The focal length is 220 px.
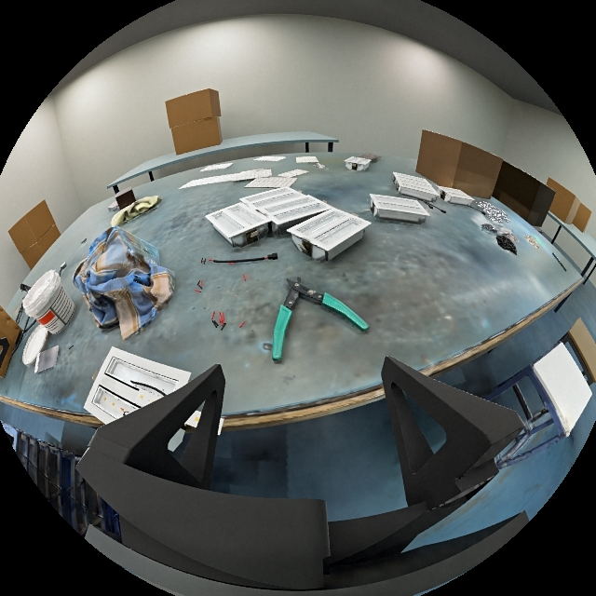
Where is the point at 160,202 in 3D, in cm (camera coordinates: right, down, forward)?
(-56.5, -39.3, 73.3)

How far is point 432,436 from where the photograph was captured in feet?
2.60

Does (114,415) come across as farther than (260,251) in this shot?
No

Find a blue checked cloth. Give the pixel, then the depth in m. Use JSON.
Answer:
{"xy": [124, 265], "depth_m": 0.301}

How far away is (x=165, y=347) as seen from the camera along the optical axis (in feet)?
0.94

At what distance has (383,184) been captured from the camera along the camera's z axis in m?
0.75

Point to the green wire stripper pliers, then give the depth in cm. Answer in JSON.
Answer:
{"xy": [329, 301], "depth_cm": 32.8}

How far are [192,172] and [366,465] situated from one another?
5.742 ft

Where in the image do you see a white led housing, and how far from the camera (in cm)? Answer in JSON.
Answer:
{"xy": [325, 236], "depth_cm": 41.2}

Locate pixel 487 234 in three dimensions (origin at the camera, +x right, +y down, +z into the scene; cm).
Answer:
(62.5, -21.0, 52.3)

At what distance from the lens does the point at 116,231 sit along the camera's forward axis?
0.939 feet

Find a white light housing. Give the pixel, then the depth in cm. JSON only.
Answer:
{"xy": [461, 196], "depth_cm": 67.0}

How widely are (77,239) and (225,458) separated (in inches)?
47.70

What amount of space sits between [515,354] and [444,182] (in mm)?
1306

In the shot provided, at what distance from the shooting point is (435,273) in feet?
1.26

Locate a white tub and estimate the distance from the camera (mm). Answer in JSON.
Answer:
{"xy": [59, 304], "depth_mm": 284}

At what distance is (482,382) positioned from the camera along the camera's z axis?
934mm

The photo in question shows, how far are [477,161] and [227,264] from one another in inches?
45.49

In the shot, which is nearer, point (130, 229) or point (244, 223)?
point (244, 223)

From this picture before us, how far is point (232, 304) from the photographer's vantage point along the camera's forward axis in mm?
342

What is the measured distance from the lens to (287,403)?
236 mm
